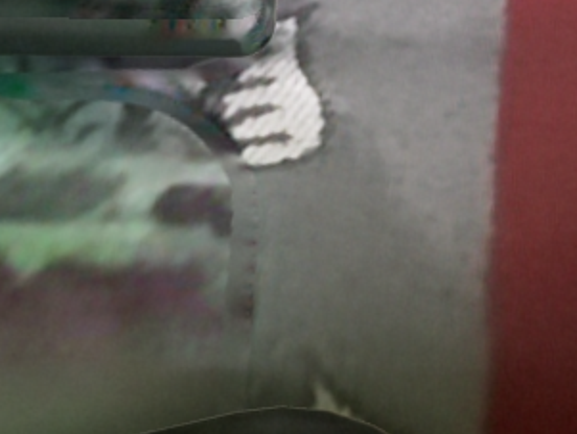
**Question:** Say the depth of pixel <217, 265>.
**Answer:** 24.7 cm.

**Question:** Identify whichever of pixel <252, 89> and pixel <73, 363> lies farther from the camera.
**Answer:** Pixel <252, 89>.

**Question:** I need to know if pixel <207, 312> is closer than 11 cm to the camera.
**Answer:** No.

**Question:** Along the viewing direction, how far away is pixel <451, 196>?
**Answer:** 26.4 cm.

**Question:** what depth is pixel <213, 102> at
**Answer:** 27.8 cm.

**Question:** Taking depth into account, what's the distance between pixel <207, 312> and pixel <73, 363>?
**Answer:** 3.0 cm.

**Question:** What depth would a depth sensor at the camera report for pixel <22, 29>?
**Answer:** 27.6 cm.

**Question:** Distance, pixel <217, 265> to pixel <22, 29>?
**Answer:** 7.9 cm.

